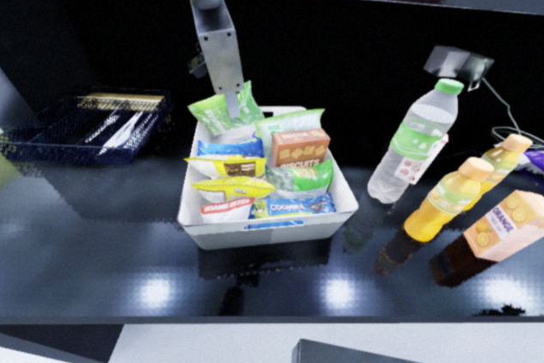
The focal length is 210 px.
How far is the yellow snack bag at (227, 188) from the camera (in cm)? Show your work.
Actual span ≈ 11.4 cm
Edges: (197, 191), (274, 186)
Apparent span = √((274 − 197)² + (191 − 186)²) = 77 px
Depth = focal length × actual span / apparent span = 210 × 11.4 / 77 = 31.1 cm
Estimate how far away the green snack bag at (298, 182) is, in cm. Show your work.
Actual span ≈ 5.2 cm
Edges: (296, 168), (301, 199)
Apparent span = √((301 − 296)² + (199 − 168)²) = 31 px
Depth = focal length × actual span / apparent span = 210 × 5.2 / 31 = 35.2 cm
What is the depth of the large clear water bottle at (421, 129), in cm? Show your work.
Actual span ≈ 21.2 cm
Edges: (374, 197), (447, 93)
Apparent span = √((447 − 374)² + (197 − 93)²) = 127 px
Depth = focal length × actual span / apparent span = 210 × 21.2 / 127 = 35.1 cm
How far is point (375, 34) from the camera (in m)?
0.636
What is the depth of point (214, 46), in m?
0.252
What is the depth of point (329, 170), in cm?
36.6
